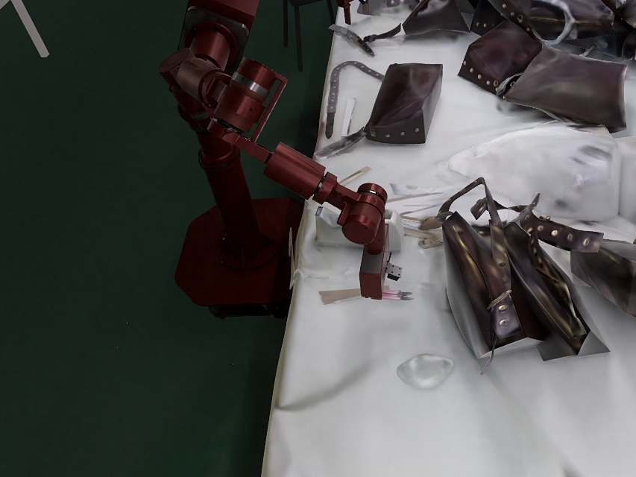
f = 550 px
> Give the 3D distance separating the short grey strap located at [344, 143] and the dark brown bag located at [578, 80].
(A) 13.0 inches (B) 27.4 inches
(B) 27.4 inches
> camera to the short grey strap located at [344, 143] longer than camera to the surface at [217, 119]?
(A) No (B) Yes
(B) Yes
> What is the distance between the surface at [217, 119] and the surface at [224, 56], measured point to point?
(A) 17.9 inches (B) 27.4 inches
(A) 17.9 inches
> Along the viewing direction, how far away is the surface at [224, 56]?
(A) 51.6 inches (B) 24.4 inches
(A) 51.6 inches
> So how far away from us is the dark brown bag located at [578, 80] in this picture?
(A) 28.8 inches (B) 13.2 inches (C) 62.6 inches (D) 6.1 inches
(C) 62.6 inches
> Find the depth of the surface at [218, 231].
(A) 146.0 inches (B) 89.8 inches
(B) 89.8 inches
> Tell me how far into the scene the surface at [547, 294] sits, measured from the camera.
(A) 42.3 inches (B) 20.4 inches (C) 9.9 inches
(A) 42.3 inches
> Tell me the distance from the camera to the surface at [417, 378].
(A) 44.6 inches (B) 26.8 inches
(A) 44.6 inches
